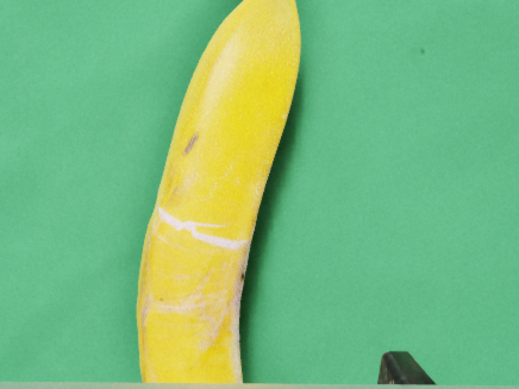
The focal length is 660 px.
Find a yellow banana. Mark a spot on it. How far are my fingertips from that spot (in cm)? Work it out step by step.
Where the fingertips would meet: pixel (177, 382), depth ≈ 14.6 cm
Yellow banana: pixel (208, 181), depth ≈ 19.1 cm
Forward = object depth − fingertip depth = 19.1 − 14.6 = 4.5 cm
Right of the fingertips ≈ 0.6 cm
Down from the fingertips ≈ -4.8 cm
Total distance = √(forward² + right² + down²) = √(4.5² + 0.6² + (-4.8)²) = 6.6 cm
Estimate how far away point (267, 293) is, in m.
0.22
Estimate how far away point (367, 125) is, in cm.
21.8
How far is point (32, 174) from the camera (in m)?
0.22
